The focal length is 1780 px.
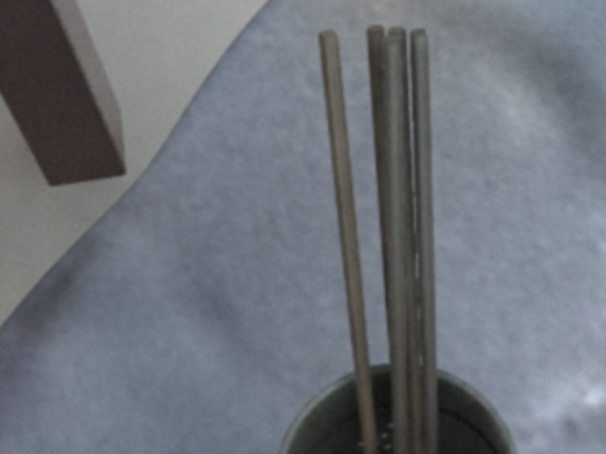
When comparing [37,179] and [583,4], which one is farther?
[37,179]

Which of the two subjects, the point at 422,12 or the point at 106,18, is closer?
the point at 422,12

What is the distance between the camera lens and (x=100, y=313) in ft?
2.440

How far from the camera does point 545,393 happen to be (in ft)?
2.326

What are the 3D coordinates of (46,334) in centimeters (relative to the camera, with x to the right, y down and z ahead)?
(-10.5, 4.4, 74.2)

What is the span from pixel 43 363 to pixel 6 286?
0.682m

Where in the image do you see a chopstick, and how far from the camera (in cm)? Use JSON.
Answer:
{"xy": [424, 140], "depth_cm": 56.1}

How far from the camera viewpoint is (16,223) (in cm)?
142.9

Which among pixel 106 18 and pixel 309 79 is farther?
pixel 106 18

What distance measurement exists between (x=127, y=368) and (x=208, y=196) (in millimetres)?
82

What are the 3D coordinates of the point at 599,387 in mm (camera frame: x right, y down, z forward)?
(118, 64, 708)

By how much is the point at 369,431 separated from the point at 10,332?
19.1 cm

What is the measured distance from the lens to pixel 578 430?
70.1 cm

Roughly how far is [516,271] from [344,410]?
12.9 cm

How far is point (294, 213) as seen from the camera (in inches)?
29.66

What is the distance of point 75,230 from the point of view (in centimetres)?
142.1

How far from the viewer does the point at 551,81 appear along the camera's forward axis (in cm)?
76.7

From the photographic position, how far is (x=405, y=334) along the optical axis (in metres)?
0.596
